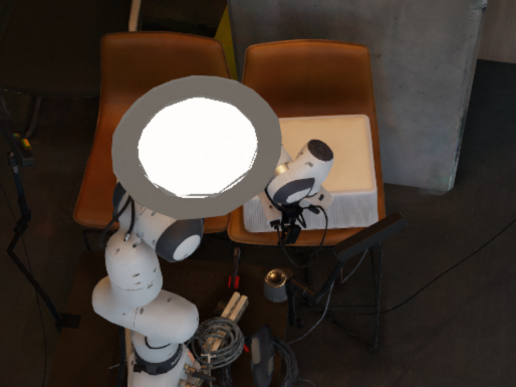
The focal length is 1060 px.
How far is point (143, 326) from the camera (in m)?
2.398
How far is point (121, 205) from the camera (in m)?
2.194
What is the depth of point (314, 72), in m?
3.077
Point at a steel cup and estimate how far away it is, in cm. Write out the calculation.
Location: (279, 295)
Opposite edges: (274, 302), (276, 268)
Apparent span = √((276 - 274)² + (302 - 268)²) = 34 px
Physical span ≈ 9.6 cm
Depth = focal length × physical span / apparent span = 1060 × 9.6 / 34 = 299.3 cm
